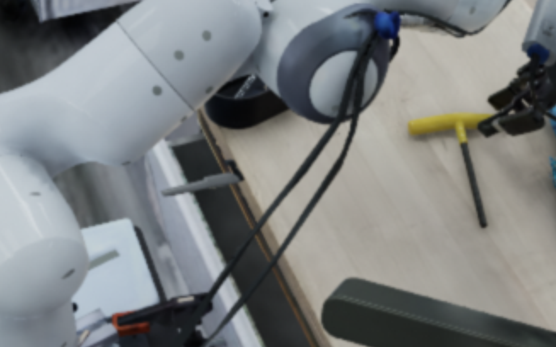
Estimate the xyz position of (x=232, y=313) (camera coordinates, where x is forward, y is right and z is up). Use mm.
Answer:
(1327, -42, -130)

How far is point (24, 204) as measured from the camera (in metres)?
1.247

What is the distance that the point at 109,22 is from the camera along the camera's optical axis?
330.1cm

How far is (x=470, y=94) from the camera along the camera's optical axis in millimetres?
1828

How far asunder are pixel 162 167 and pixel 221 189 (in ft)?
0.472

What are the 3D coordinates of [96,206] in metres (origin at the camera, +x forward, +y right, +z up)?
(2.878, -0.362, -0.066)

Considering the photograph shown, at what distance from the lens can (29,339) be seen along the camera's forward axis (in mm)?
1380

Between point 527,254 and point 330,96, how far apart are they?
0.451 m

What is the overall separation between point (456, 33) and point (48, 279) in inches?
18.56

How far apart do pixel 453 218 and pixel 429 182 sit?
0.065m

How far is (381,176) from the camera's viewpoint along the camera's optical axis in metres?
1.719

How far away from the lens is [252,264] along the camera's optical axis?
1.827m

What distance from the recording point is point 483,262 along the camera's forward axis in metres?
1.616

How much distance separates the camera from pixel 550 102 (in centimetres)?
167.3

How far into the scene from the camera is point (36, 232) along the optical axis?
123.2cm

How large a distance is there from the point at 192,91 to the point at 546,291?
52.7 centimetres

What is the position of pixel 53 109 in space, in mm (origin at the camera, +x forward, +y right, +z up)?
(1280, -199, 57)
